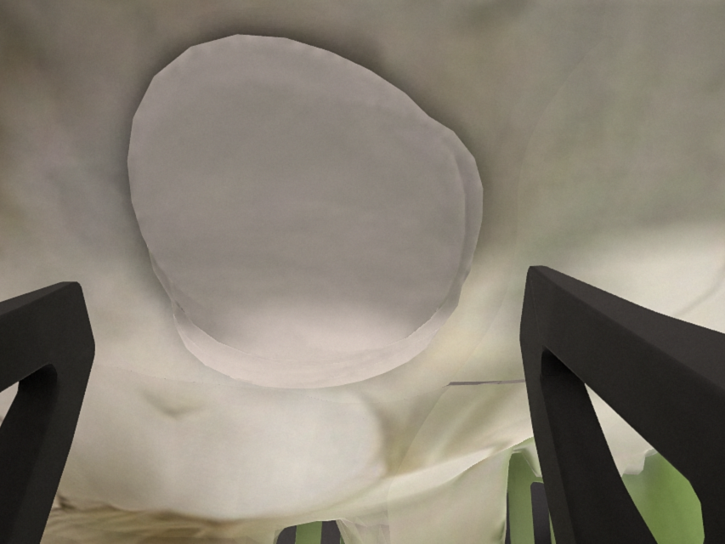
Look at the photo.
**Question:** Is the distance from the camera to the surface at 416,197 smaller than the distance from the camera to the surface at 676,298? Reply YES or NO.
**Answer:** YES

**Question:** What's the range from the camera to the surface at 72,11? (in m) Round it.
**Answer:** 0.11 meters or so.

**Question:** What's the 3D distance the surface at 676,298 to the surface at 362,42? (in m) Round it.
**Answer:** 0.11 meters

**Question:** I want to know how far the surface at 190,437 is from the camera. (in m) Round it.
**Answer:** Somewhere near 0.18 meters.

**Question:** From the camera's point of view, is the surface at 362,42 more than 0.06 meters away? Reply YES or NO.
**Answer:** YES

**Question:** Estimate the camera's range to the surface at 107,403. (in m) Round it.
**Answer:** Roughly 0.18 meters.

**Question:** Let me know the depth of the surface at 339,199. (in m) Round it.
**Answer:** Approximately 0.12 meters.

